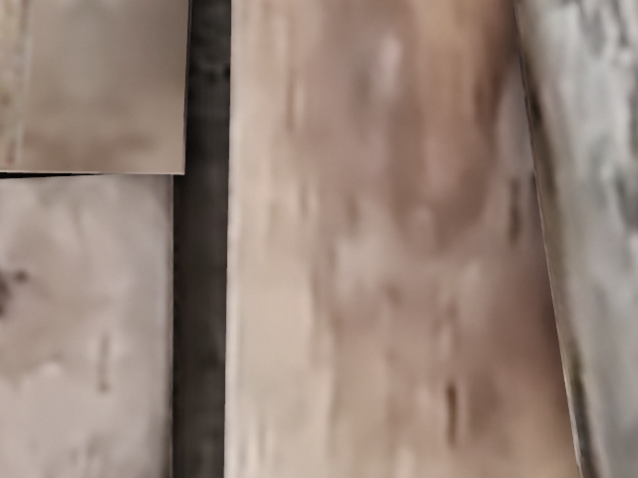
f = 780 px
**The surface at (208, 126) is less than 0.35 meters from camera, true?
[1] No
[2] Yes**
2

**What depth would a depth sensor at the camera report for the surface at (187, 424)?
[1] 0.146 meters
[2] 0.267 meters**
1

**Along the viewing direction, how far away is the surface at (421, 130)?
[1] 0.298 meters
[2] 0.436 meters
[3] 0.139 meters
[4] 0.204 meters**
3

**Is the surface at (552, 338) in excess of 0.06 meters from the lens?
[1] No
[2] Yes**
2

**0.1 meters — is the surface at (109, 318) closer than that to the camera?
[1] Yes
[2] No**
2

